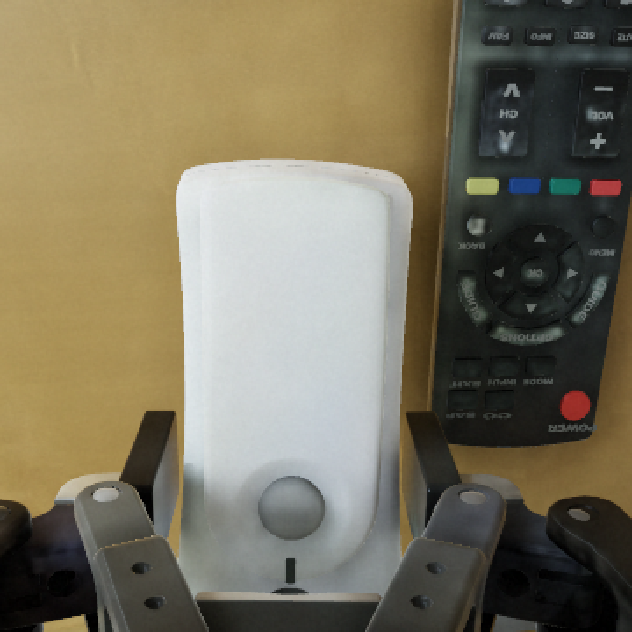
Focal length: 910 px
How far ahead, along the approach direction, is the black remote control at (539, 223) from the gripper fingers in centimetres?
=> 3.8
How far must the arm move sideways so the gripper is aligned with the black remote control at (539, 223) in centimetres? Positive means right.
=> 6.5
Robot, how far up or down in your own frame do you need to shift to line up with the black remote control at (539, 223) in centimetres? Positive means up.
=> 4.3
